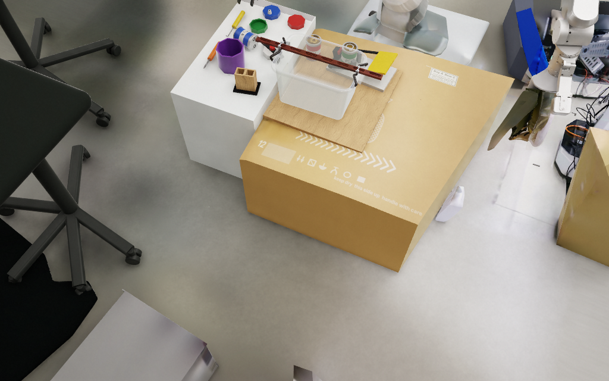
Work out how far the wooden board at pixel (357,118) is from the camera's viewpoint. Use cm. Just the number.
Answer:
164
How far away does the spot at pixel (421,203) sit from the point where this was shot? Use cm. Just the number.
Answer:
148
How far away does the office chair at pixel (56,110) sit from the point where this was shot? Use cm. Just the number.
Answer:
132
